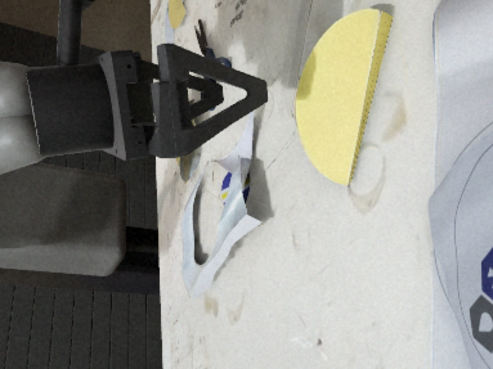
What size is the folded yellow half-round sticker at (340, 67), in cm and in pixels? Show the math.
True span ~ 11.2 cm
Edges: (315, 168), (355, 11)
Span in pixels = sqrt((355 - 315)**2 + (168 - 11)**2) = 162 px
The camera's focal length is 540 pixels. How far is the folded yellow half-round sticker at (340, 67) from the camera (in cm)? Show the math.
Depth = focal length * true span / span in pixels = 540 * 11.2 / 162 = 37.3 cm
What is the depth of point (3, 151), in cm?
32.7
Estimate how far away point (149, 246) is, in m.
1.05
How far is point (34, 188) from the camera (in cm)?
87.2
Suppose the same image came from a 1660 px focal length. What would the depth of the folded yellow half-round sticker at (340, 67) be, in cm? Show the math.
Depth = focal length * true span / span in pixels = 1660 * 11.2 / 162 = 114.8 cm
